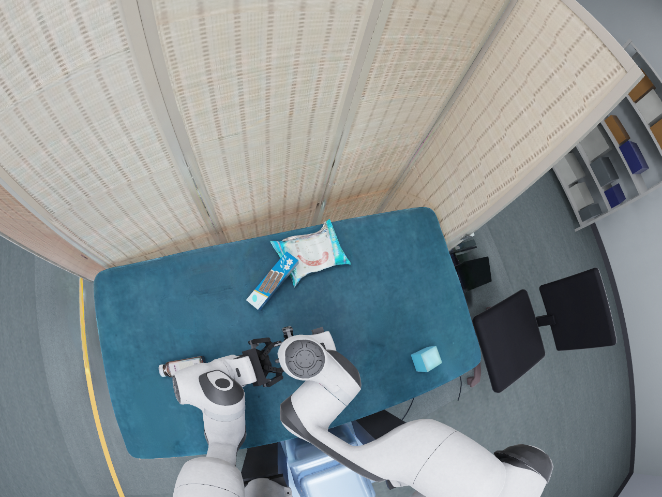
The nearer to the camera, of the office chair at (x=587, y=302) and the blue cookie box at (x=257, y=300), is the blue cookie box.
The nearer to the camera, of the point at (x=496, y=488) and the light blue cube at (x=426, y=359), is the point at (x=496, y=488).
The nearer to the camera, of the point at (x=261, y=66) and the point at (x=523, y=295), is the point at (x=261, y=66).
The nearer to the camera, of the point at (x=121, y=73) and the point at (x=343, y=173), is the point at (x=121, y=73).
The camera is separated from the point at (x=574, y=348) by one hundred sixteen centimetres.
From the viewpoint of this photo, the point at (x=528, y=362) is one hundred thirty-two centimetres away.
